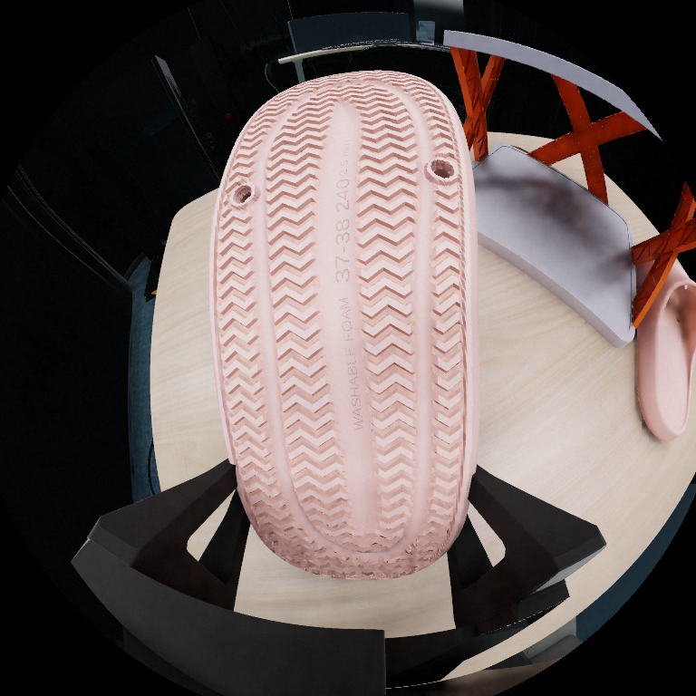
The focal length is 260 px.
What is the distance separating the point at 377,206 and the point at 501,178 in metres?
0.275

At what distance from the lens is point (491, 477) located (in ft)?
0.221

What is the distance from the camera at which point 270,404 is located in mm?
81

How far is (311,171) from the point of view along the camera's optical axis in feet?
0.248

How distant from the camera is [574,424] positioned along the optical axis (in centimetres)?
13.3

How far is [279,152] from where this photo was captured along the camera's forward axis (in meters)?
0.078

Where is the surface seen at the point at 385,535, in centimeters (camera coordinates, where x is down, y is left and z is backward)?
(6.5, -1.3, -7.4)

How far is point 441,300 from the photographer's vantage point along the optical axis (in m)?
0.071

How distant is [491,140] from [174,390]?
548 mm

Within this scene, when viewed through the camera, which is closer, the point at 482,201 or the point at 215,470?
the point at 215,470

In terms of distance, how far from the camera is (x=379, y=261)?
2.86 inches

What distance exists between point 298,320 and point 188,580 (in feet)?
0.287

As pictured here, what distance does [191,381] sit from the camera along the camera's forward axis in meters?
0.183

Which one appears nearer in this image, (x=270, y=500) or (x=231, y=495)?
(x=270, y=500)

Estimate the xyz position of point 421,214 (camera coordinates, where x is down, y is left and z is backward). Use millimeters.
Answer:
(-43, -24, -73)

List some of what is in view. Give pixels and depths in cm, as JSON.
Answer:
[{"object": "shoe rack", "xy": [584, 270], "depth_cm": 16.5}]

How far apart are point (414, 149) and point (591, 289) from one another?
0.702 ft

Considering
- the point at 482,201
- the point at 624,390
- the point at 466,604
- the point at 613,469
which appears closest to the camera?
the point at 466,604
